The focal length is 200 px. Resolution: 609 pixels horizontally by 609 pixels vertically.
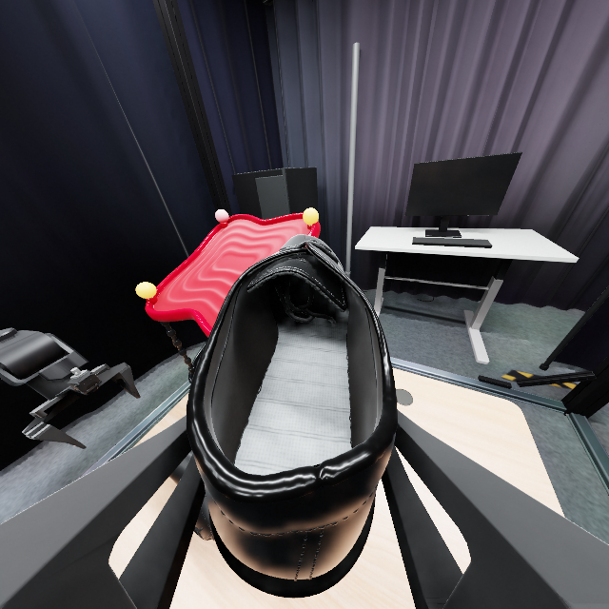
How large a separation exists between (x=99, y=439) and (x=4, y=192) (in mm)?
1305

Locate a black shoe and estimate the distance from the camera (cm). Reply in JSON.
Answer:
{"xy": [262, 393], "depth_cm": 12.3}

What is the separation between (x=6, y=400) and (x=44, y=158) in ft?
3.893

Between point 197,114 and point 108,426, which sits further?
point 108,426

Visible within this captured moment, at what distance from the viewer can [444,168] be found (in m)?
1.283

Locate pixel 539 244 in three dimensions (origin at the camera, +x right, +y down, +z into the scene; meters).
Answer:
(1.375, -0.354, 1.170)

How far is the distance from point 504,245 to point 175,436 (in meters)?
1.736

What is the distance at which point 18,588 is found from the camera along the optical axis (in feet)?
0.095

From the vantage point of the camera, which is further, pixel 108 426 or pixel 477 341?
pixel 477 341

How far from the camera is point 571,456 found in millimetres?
922

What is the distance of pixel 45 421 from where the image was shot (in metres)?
0.343

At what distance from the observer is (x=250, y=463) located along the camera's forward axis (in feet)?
0.310

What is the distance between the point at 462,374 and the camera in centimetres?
131.9

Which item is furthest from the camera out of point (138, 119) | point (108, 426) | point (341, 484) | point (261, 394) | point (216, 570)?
point (108, 426)

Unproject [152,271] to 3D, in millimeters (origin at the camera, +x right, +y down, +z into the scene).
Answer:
(-1020, -221, 1341)

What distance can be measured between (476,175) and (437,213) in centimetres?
26.7

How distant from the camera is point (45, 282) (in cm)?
101.0

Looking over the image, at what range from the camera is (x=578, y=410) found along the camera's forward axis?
1022 mm
